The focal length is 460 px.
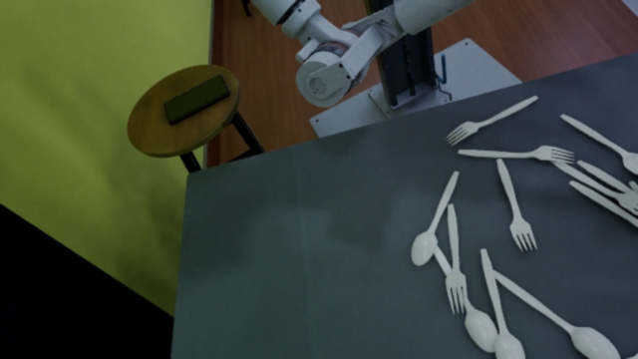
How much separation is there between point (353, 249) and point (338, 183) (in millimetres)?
130

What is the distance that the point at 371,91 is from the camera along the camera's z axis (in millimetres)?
1367

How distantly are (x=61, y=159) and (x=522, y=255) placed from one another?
3.158ft

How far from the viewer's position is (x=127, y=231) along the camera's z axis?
1.202 metres

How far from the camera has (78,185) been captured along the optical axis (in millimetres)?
1061

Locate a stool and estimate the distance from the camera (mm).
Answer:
(186, 135), 1070 mm

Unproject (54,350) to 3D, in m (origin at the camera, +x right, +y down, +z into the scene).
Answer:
(-0.339, 0.219, 0.584)

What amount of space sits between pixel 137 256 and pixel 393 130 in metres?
0.793

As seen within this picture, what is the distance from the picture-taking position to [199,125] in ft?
3.536

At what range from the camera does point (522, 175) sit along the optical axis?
27.31 inches

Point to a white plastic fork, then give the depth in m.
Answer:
(476, 126), 0.758 m

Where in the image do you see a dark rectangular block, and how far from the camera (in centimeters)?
(206, 89), 113.3 centimeters

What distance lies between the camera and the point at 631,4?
2.040 m

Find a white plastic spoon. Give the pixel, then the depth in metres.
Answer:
[513, 349], 0.547 metres

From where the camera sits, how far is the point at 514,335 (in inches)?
22.37

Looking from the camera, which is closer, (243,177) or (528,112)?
(528,112)

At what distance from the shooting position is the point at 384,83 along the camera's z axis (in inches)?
47.44

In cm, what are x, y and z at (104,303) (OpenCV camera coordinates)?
(-32.9, 19.0, 69.8)

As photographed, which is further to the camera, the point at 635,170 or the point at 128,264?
the point at 128,264

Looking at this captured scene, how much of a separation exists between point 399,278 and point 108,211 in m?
0.813

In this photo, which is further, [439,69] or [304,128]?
[304,128]
